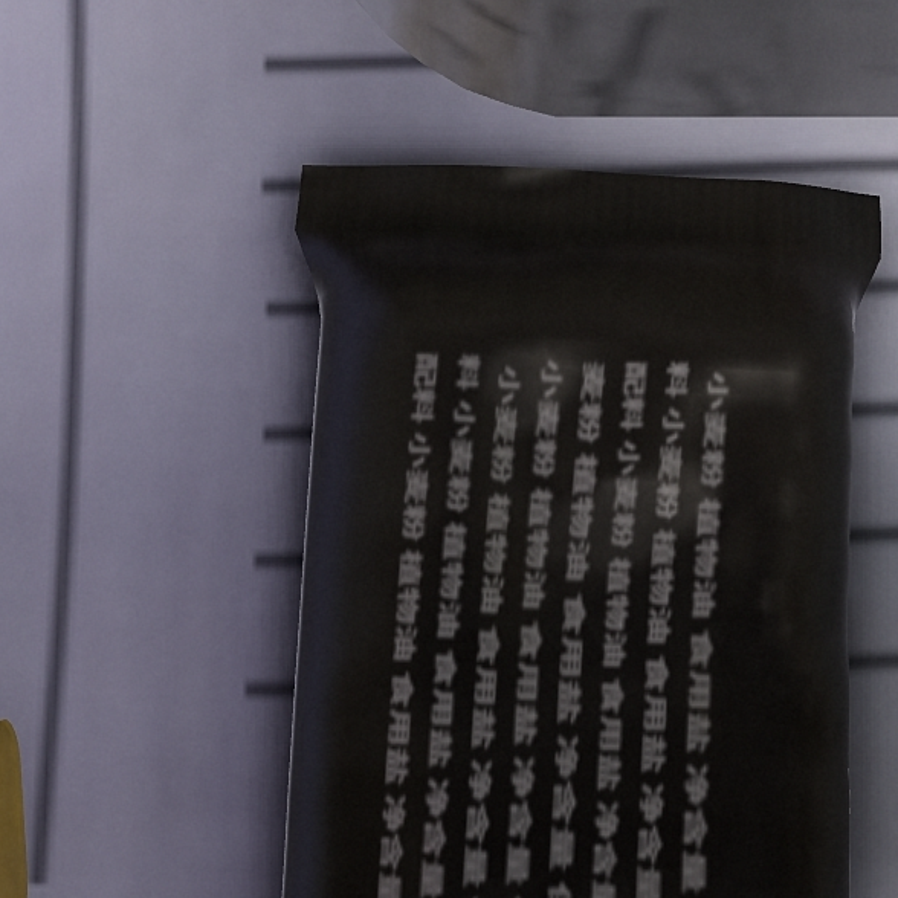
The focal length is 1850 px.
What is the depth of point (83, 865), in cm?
18.6
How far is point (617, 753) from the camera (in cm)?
17.3
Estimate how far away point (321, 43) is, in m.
0.20
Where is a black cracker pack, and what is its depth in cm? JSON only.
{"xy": [663, 663], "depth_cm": 17.4}
